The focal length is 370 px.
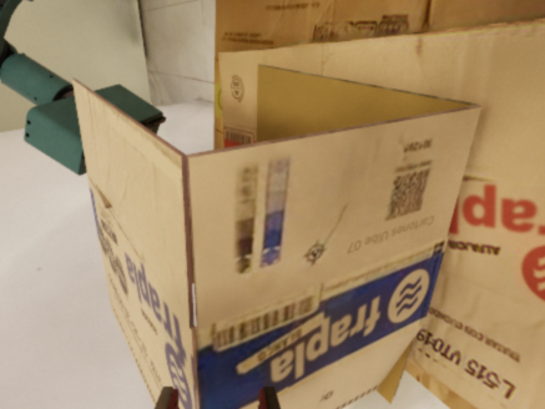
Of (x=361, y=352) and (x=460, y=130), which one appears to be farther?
(x=361, y=352)

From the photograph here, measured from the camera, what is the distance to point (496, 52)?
24.9 centimetres

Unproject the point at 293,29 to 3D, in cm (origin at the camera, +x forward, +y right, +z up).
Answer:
(39.7, 2.2, 19.0)

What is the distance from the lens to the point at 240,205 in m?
0.167

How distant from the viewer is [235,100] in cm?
47.9

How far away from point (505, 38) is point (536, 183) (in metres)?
0.092

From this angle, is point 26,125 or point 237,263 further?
point 26,125

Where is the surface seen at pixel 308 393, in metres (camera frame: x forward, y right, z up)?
(0.274, 0.023, -0.131)

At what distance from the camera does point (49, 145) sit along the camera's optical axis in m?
0.364

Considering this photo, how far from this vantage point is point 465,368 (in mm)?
313

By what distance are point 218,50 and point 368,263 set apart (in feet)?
1.314

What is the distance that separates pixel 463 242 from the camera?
0.296 metres

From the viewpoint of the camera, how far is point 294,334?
0.230m

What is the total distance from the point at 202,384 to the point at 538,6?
292 mm

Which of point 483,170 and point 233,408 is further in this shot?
point 483,170

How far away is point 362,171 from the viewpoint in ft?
0.661

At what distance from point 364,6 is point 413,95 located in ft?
0.377

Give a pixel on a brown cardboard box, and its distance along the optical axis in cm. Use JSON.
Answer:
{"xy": [321, 312], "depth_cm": 23.5}
